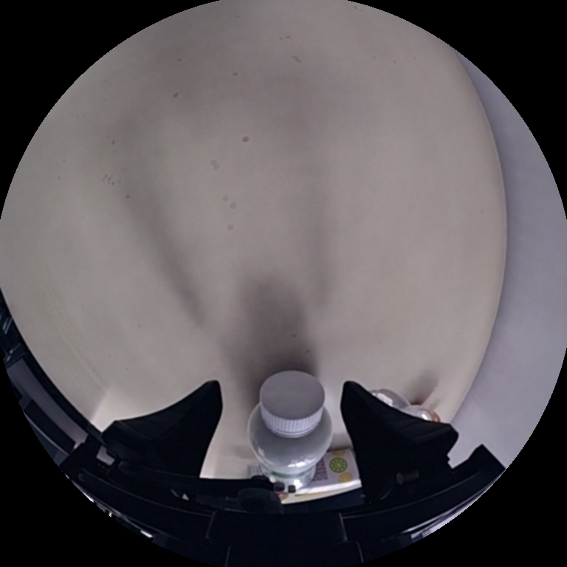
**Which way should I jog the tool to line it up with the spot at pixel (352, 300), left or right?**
right

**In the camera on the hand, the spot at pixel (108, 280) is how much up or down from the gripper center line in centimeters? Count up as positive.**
6.8

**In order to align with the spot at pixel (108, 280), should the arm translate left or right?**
left

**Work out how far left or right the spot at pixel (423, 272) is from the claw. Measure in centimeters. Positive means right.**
10.4

